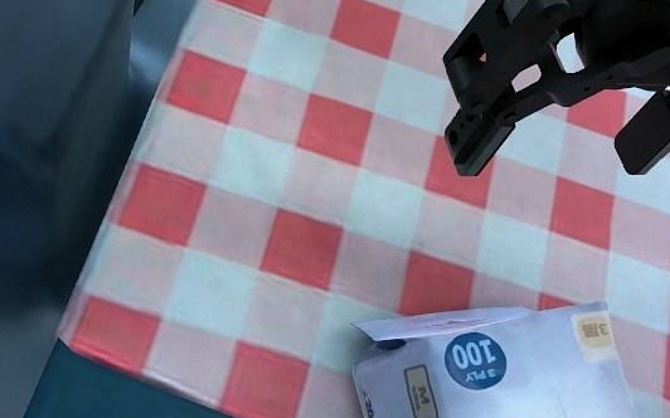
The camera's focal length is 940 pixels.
Looking at this photo, what's the depth of pixel (372,87)? 0.582 meters, roughly.
Is pixel (403,158) less than 0.3 meters from the camera? Write 1 for yes and 0 for no. 0
Please compare pixel (242,42) and pixel (658,72) and say which is nearer to the camera. Pixel (658,72), by the look of it.
Can you tell how far pixel (596,374) is from the camera? Maybe 0.433 meters.
Along the viewing direction, how far away is pixel (490,416)? About 0.411 meters from the camera.
